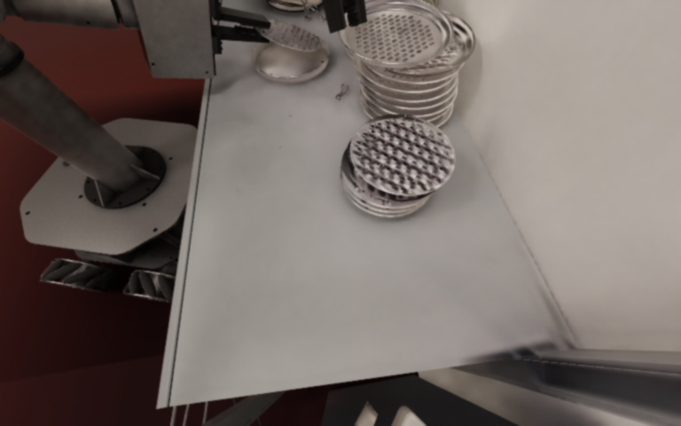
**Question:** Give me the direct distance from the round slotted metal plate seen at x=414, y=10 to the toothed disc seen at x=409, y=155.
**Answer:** About 24.5 cm

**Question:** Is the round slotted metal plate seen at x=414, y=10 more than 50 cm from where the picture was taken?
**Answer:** No

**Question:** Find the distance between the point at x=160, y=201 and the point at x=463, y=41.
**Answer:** About 89.3 cm

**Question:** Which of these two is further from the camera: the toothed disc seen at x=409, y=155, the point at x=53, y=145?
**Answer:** The point at x=53, y=145

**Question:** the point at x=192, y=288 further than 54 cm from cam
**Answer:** No

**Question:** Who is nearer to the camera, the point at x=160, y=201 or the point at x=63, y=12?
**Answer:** The point at x=63, y=12

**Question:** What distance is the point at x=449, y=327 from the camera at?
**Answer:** About 25.9 cm

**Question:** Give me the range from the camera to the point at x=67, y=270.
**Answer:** About 81.3 cm

